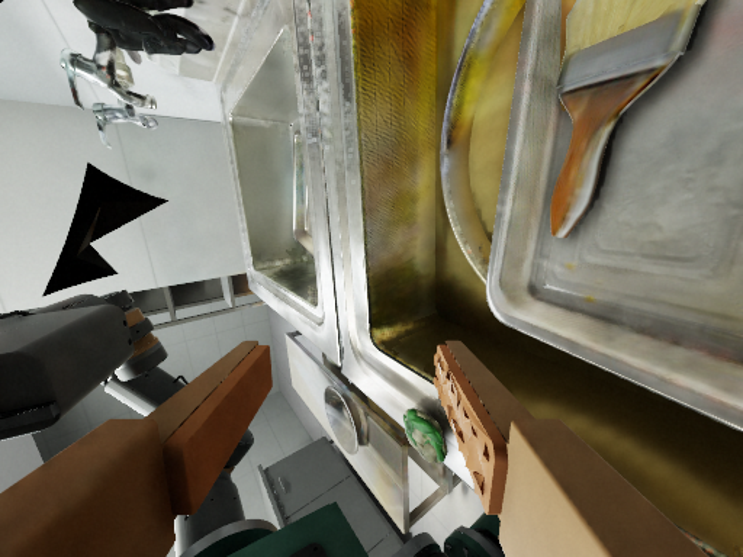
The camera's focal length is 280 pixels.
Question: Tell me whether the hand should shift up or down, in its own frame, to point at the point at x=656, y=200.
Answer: up

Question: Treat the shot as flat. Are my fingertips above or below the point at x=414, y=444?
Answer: above

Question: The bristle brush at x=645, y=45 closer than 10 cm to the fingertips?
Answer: nope

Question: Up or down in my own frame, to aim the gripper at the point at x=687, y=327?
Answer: down

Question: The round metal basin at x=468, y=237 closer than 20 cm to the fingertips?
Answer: nope

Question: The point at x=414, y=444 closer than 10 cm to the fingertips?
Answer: nope

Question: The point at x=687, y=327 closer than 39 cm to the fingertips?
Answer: yep

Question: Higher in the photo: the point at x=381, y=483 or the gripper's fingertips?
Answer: the gripper's fingertips

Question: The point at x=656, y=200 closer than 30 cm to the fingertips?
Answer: yep

